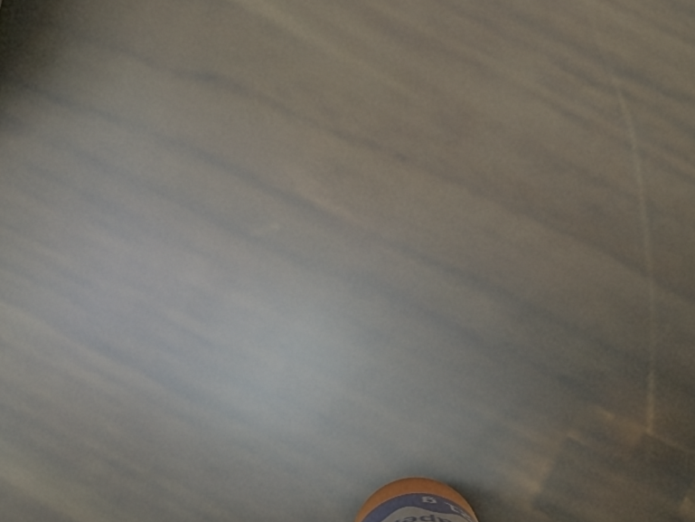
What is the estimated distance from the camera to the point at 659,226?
0.151 m

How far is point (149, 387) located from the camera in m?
0.154

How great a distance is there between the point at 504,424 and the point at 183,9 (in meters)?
0.106

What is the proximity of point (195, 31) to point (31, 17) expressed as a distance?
0.034 meters

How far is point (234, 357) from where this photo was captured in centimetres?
15.4

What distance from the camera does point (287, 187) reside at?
0.156m

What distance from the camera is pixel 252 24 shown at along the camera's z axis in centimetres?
16.0

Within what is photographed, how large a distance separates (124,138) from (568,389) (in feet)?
0.336

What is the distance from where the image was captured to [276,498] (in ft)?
0.494

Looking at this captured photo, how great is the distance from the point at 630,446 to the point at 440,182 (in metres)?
0.064

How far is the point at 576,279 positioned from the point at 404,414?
44mm

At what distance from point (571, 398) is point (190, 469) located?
0.077 metres

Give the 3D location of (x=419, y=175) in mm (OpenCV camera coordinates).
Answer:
(15, -17, 155)

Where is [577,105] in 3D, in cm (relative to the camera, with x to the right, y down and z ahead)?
(4.6, -3.1, 15.4)

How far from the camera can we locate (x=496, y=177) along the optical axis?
15.4 centimetres

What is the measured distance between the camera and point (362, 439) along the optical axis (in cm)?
15.1

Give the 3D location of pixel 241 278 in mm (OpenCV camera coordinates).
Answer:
(-21, 3, 155)

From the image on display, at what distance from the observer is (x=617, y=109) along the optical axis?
0.154 metres
